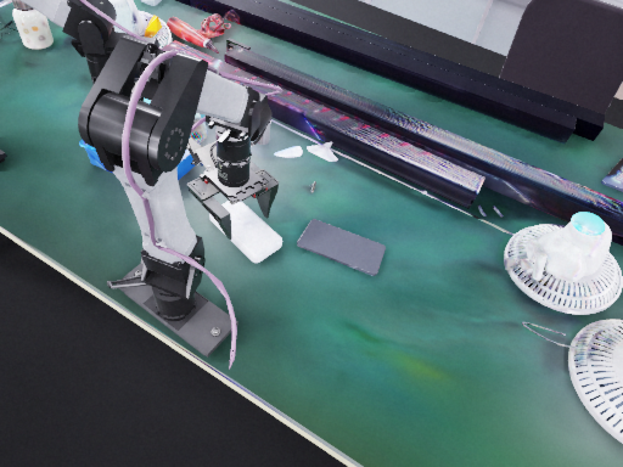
the white water bottle seen at <33, 33>–the dark phone seen at <332, 243> distance: 965mm
the white desk fan seen at <582, 270> depth from viewpoint: 830mm
depth to the white water bottle seen at <33, 33>: 1173mm
farther object (the spot at <169, 421> | the long dark strip seen at <342, 135>): The spot at <169, 421>
estimated depth of the dark phone seen at <332, 243>: 909mm
measured distance the long dark strip seen at <342, 135> to the white desk fan seen at <582, 270>: 569mm
more distant: the spot at <297, 50> or the spot at <464, 167>: The spot at <297, 50>
far object the spot at <535, 360> vs the spot at <298, 162>: The spot at <298, 162>
